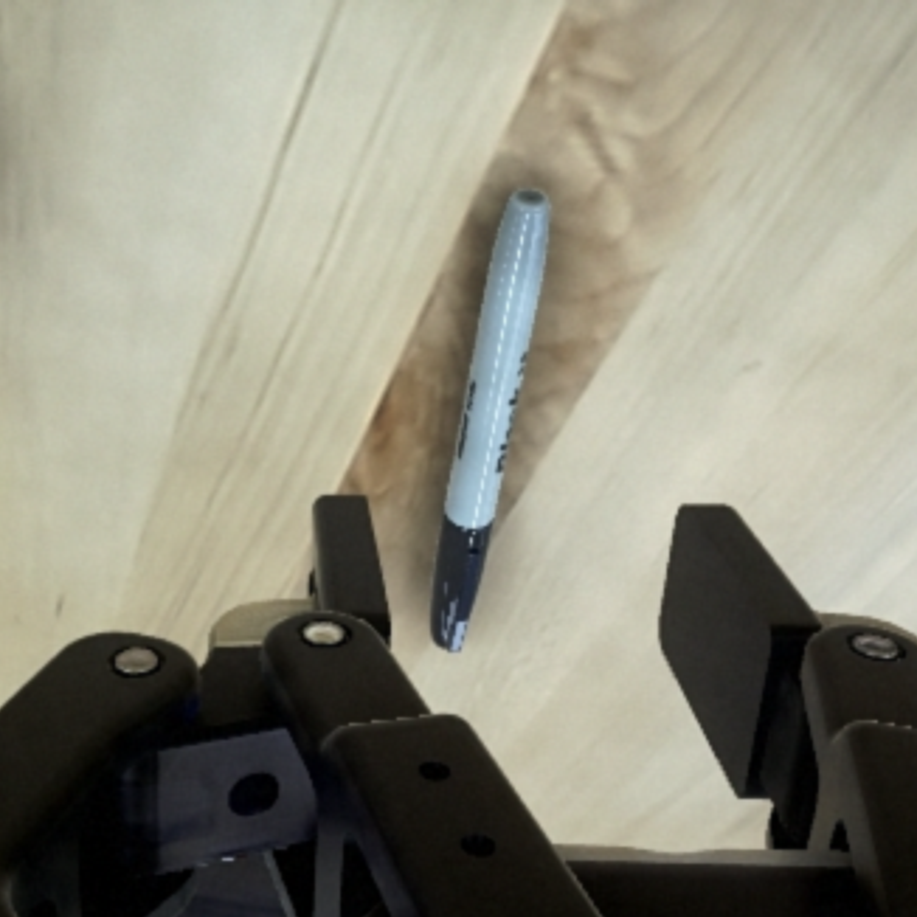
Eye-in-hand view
<question>Find the true width of the grey pen located at (521, 234). Round it.</question>
<answer>Looks like 0.01 metres.</answer>
<question>From the camera, how far is the grey pen located at (521, 234)? Round it.</question>
<answer>0.24 metres.</answer>
